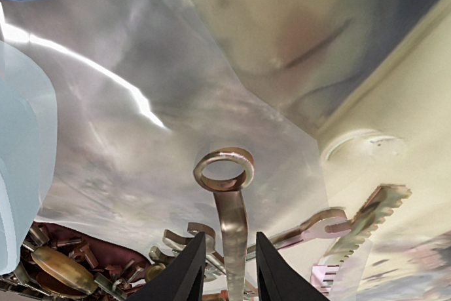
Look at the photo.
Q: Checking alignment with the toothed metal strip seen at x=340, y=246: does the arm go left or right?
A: Right
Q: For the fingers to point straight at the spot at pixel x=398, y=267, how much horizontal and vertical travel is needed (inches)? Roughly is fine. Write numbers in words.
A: Six inches to the right; four inches down
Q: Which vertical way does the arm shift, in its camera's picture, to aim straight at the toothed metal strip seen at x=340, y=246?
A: Down
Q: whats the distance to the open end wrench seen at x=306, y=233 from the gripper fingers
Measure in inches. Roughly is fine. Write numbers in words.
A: Three inches
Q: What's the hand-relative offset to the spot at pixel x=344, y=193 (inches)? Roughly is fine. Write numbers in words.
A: Three inches to the right; zero inches up; one inch forward
